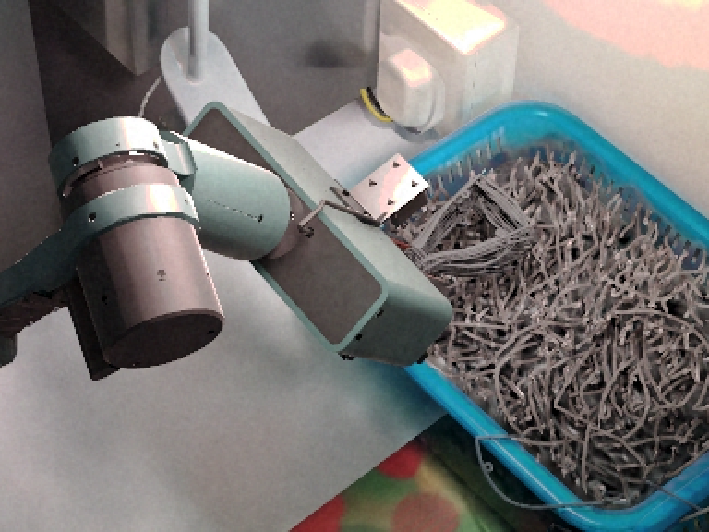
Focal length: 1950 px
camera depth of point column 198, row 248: 83.6 cm
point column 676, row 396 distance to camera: 109.1 cm
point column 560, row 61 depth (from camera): 122.7 cm
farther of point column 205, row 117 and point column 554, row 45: point column 554, row 45
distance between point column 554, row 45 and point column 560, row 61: 1.1 cm
